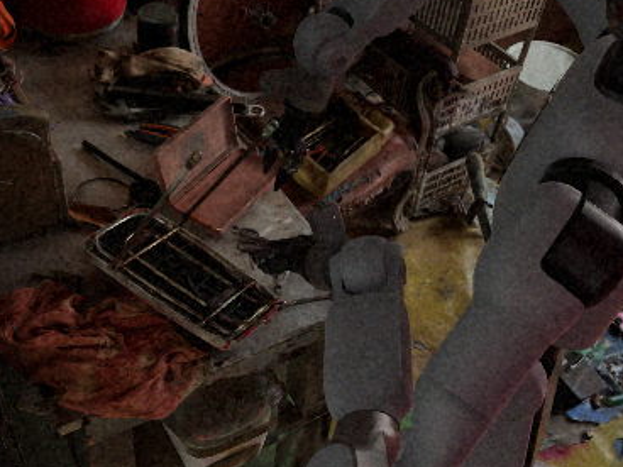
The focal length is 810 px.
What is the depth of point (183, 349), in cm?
133.3
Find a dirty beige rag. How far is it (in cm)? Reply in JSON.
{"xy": [181, 61], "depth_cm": 184.5}
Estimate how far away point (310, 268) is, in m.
1.14
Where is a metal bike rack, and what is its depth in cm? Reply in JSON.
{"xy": [176, 283], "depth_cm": 139.1}
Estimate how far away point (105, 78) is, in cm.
179.1
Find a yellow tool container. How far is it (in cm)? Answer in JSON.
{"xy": [352, 109], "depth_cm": 220.8}
